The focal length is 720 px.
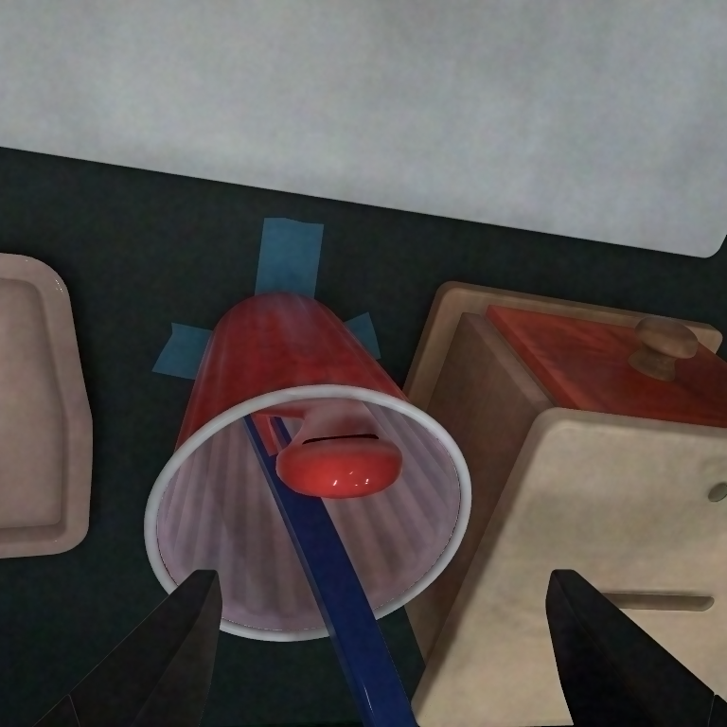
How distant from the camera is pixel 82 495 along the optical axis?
31.7 cm

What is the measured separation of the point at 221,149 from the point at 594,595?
206 mm

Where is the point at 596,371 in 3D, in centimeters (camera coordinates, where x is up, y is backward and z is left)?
(-0.3, -27.2, -8.8)

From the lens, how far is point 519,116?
28.0 centimetres

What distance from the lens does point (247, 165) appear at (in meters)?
0.268

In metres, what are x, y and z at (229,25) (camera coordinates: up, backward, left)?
(0.115, -0.244, 0.045)

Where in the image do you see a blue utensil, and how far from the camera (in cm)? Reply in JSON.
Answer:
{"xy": [332, 593], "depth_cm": 22.5}

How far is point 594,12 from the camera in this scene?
26.6cm

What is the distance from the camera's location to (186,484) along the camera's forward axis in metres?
0.250

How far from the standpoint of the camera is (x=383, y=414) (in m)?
0.286

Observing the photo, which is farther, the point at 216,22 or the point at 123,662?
the point at 216,22

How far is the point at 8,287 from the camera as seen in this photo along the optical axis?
0.273 metres

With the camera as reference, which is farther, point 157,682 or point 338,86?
point 338,86

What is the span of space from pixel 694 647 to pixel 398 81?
0.831ft

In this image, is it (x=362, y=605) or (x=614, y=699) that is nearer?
(x=614, y=699)

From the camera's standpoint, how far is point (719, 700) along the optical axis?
0.310ft

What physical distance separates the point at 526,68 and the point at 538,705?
0.251 metres

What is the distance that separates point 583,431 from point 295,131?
148 millimetres
